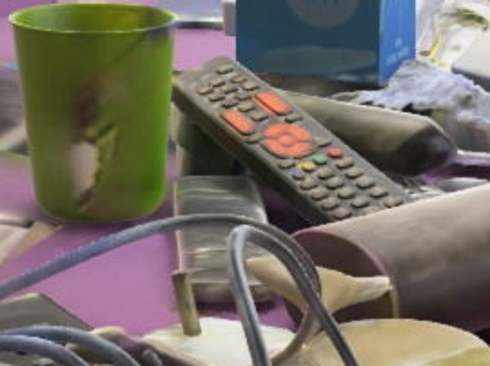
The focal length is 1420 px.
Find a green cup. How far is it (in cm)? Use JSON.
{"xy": [120, 120], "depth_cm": 63.1}
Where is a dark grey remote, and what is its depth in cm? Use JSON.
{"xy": [249, 127], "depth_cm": 66.8}
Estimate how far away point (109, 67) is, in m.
0.619
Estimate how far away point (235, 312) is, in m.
0.558
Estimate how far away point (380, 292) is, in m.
0.484
